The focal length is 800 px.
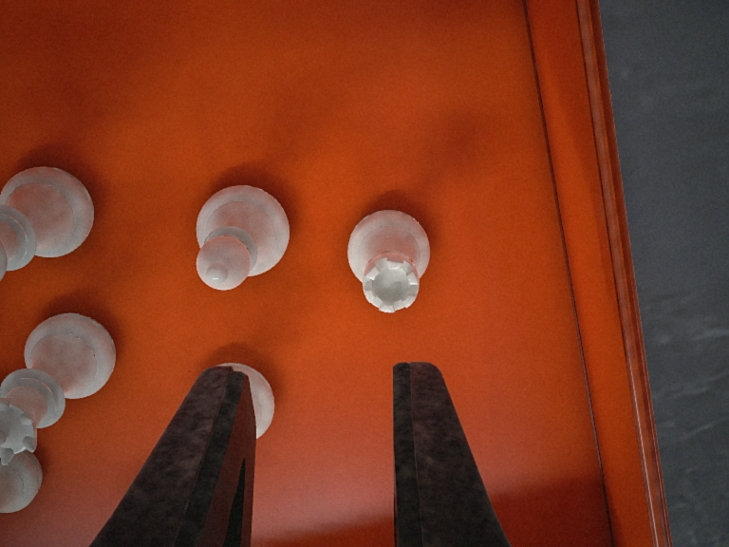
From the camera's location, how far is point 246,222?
16.5cm

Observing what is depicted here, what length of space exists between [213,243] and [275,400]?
0.056 metres

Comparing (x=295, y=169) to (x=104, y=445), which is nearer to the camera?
(x=295, y=169)

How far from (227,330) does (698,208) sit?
0.365ft

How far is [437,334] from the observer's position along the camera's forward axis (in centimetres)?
18.6

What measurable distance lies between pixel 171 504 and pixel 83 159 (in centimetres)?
11.3

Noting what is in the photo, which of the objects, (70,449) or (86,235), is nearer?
(86,235)

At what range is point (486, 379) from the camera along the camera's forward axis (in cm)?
18.9

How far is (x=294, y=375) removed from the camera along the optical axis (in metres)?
0.189

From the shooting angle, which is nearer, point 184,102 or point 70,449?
point 184,102

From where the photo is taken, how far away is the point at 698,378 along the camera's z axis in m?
0.193

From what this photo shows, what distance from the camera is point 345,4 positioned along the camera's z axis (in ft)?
0.537

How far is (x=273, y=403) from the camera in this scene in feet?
0.611

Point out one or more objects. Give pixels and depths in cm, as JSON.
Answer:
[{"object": "white chess rook", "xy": [388, 265], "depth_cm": 15.1}]

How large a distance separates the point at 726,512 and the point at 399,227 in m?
0.116

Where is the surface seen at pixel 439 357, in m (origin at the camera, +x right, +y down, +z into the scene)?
(0.018, 0.020, 0.187)

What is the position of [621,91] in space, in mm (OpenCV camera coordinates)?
(56, -39, 173)

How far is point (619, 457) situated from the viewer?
6.65 inches
